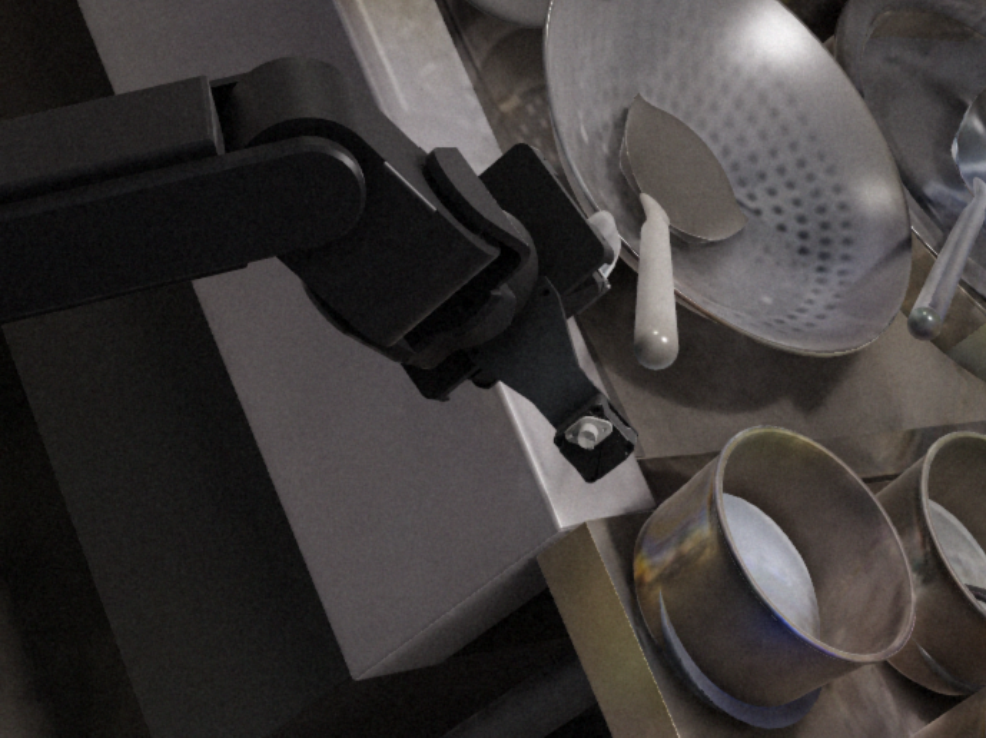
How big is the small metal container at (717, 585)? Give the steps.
Actual span: about 12.2 cm
Edge pixels: (698, 473), (838, 677)
Span in pixels = sqrt((838 - 698)^2 + (677 - 473)^2) = 247 px
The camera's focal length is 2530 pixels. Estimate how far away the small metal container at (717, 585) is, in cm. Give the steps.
Depth = focal length * actual span / span in pixels = 2530 * 12.2 / 247 = 125.0 cm
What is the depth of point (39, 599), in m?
2.032
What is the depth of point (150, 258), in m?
0.945
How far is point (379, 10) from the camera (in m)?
1.408
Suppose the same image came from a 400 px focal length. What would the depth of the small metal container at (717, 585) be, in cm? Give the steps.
Depth = focal length * actual span / span in pixels = 400 * 12.2 / 247 = 19.8 cm
